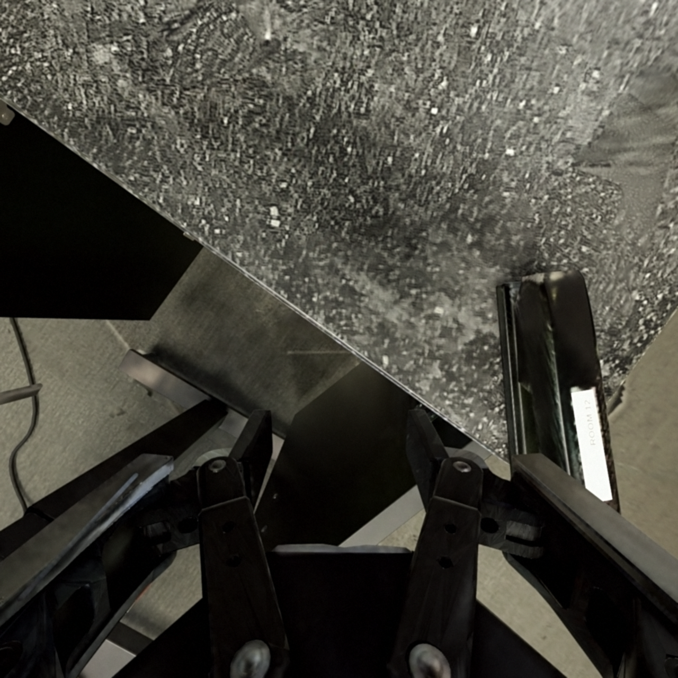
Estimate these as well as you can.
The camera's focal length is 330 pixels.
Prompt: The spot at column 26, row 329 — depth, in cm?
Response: 105.4 centimeters

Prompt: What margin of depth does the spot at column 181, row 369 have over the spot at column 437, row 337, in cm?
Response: 85.4 centimeters

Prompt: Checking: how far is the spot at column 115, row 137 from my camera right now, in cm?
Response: 20.8 centimeters

